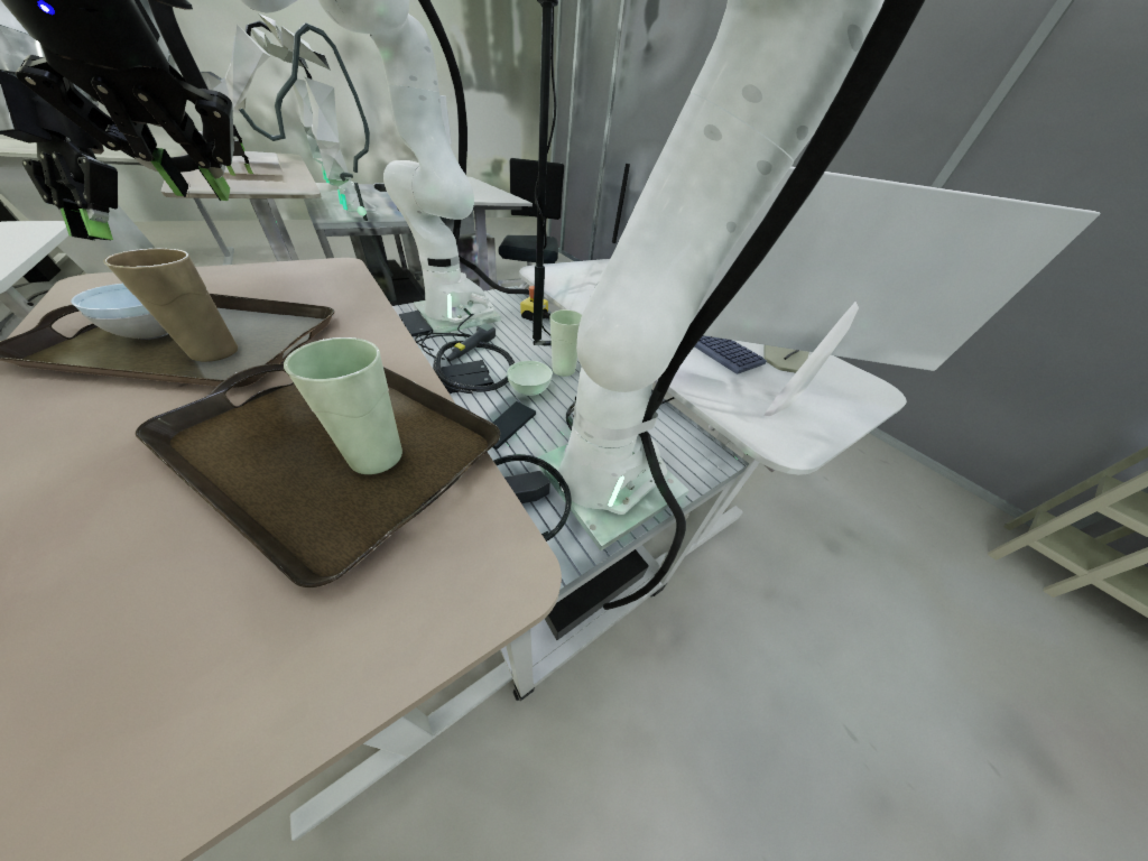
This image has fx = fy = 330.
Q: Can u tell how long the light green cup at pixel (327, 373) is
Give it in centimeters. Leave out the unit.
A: 16.9
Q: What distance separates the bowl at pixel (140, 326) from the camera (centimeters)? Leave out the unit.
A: 57.5
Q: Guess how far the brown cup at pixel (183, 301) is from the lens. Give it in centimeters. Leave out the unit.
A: 51.5
